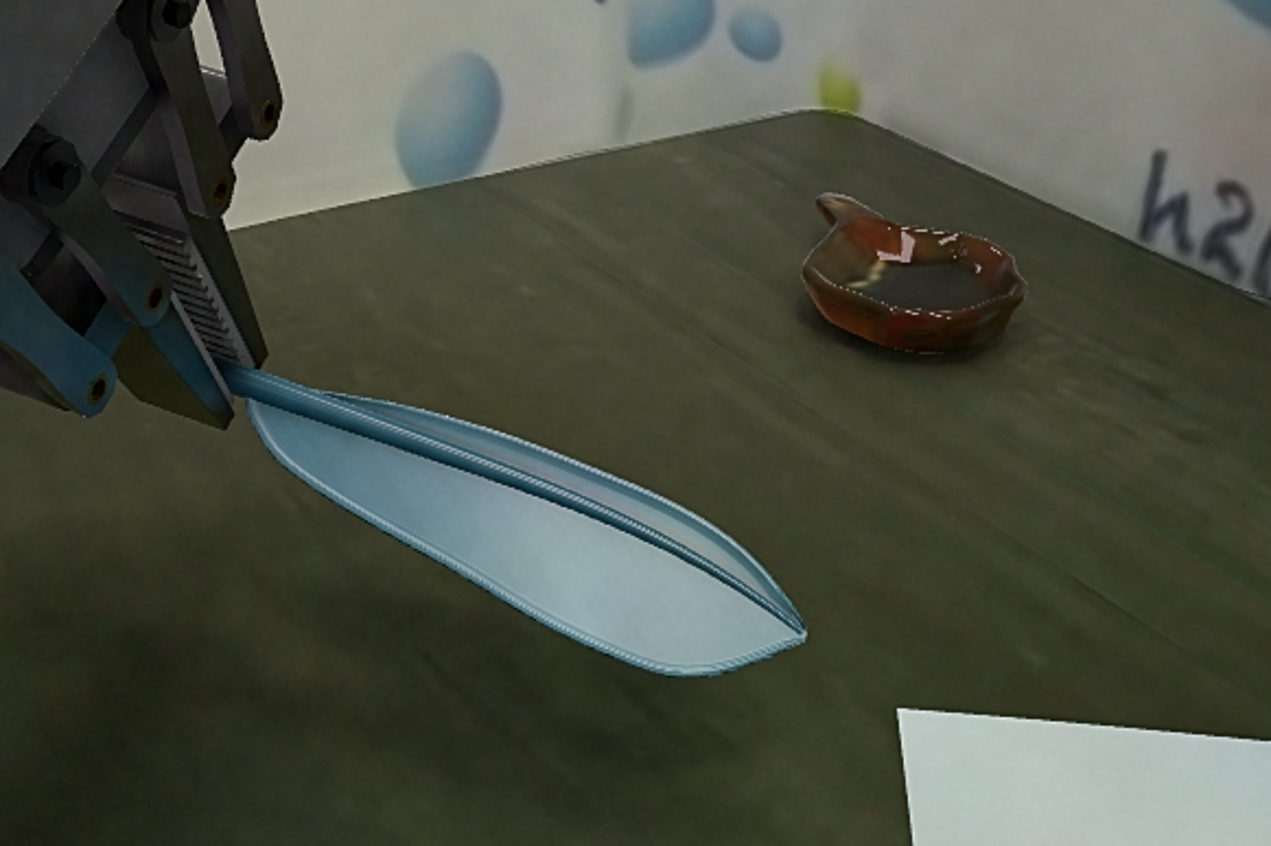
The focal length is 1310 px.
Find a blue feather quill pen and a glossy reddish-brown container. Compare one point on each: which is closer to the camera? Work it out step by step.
Blue feather quill pen: pixel (526, 499), depth ≈ 28.2 cm
Glossy reddish-brown container: pixel (902, 276), depth ≈ 47.4 cm
Compare the depths: 28.2 < 47.4
Closer: blue feather quill pen
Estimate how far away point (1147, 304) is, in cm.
48.6
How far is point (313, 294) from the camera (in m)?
0.481
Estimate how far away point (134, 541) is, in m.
0.356
